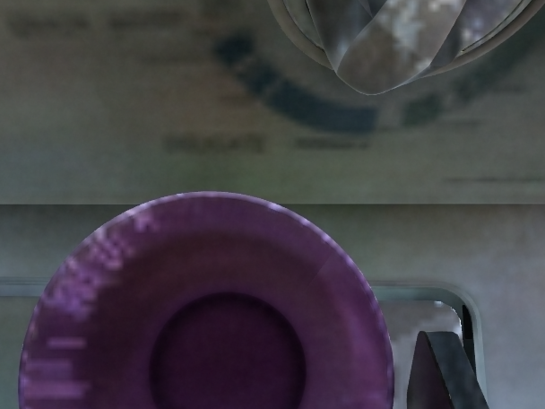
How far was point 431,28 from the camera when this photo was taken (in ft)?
0.410

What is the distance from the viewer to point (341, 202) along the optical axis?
213 millimetres

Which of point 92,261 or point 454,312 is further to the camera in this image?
point 454,312

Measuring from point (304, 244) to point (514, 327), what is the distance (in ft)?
0.416

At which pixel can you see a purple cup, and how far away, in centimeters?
(133,395), 17.8 centimeters

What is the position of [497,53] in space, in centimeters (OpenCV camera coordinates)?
(5.8, -3.9, 15.8)

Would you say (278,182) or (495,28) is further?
(278,182)

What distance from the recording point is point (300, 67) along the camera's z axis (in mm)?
160

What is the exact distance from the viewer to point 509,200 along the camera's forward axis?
214 millimetres

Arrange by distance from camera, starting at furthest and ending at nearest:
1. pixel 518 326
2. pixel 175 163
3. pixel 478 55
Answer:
pixel 518 326, pixel 175 163, pixel 478 55

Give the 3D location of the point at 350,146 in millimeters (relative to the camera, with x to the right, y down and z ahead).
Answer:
(24, -18, 187)

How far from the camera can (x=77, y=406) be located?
138 millimetres

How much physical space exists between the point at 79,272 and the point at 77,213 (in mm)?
105

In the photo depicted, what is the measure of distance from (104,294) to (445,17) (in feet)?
0.332

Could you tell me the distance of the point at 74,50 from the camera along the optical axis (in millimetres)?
154

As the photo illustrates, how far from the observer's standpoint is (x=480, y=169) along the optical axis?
198 millimetres

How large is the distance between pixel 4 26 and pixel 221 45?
0.054 meters

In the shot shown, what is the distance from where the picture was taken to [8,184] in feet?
0.661
